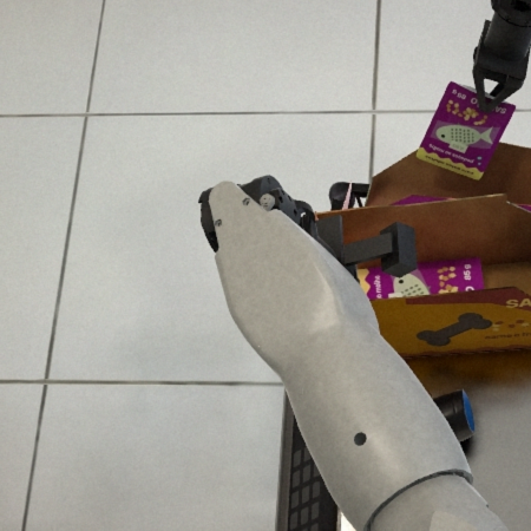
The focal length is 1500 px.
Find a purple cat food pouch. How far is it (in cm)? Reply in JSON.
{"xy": [471, 133], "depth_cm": 203.0}
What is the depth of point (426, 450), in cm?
111.5
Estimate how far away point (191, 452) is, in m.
2.629
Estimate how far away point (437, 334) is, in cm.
154.8
